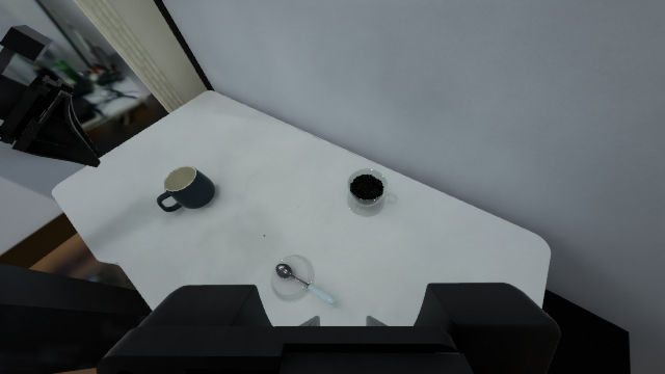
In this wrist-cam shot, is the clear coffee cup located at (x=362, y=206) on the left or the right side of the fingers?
Right.
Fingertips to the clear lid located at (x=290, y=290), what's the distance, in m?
Roughly 0.323 m.
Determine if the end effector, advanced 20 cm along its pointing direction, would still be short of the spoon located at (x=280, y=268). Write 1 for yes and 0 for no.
1
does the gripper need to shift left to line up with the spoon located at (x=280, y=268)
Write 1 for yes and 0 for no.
1
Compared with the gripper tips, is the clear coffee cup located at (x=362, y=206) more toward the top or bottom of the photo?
Top.
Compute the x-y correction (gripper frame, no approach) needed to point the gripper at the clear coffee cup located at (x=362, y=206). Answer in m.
0.050 m right, 0.054 m down.
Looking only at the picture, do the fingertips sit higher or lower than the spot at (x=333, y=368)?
Higher.
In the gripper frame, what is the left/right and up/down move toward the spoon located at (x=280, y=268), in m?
0.127 m left, 0.175 m down.
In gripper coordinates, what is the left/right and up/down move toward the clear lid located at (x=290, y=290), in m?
0.099 m left, 0.201 m down.
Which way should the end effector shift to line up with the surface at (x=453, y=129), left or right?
Right.
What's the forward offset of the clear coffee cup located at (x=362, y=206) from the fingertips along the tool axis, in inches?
Roughly 12.9 in.
